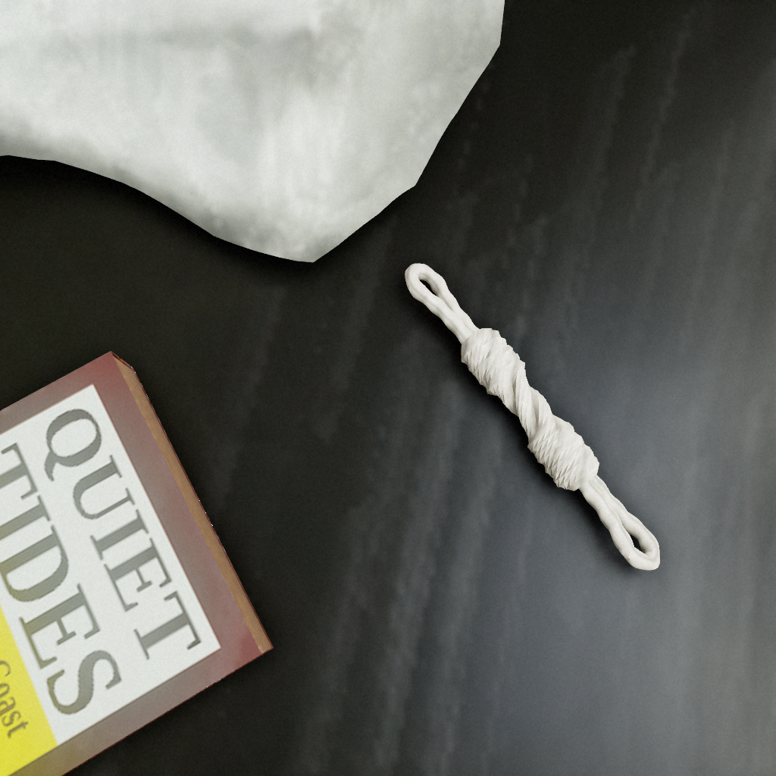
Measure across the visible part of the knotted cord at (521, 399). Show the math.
Physical span ≈ 12.2 cm
Endpoints: (417, 263), (651, 569)
Span in pixels = sqrt((651 - 417)^2 + (569 - 263)^2) = 385 px
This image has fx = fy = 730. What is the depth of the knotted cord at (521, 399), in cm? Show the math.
Distance from the camera = focal length * physical span / span in pixels = 730 * 12.2 / 385 = 23.1 cm
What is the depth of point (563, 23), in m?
0.28
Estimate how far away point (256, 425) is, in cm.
24.3
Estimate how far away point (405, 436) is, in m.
0.24
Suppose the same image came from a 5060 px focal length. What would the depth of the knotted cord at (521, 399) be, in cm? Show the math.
Distance from the camera = focal length * physical span / span in pixels = 5060 * 12.2 / 385 = 160.3 cm
